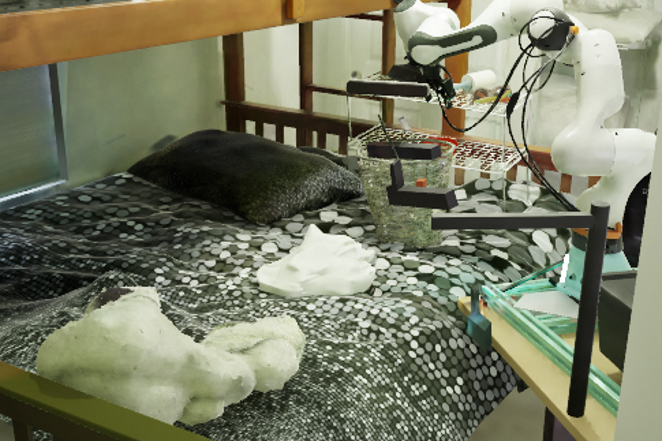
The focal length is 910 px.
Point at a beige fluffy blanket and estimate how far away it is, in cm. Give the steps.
Location: (94, 347)
Edge pixels: (53, 333), (284, 381)
Size in the image = √((284 − 53)² + (381 − 333)²) = 236 px
Physical size ≈ 42.2 cm
Distance from the camera = focal length × physical size / size in the image = 910 × 42.2 / 236 = 162.7 cm
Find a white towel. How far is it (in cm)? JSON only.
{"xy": [329, 271], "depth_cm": 224.6}
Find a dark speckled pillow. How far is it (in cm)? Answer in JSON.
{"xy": [205, 169], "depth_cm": 289.8}
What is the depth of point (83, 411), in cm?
146.0
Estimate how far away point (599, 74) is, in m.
2.10
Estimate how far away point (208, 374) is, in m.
1.60
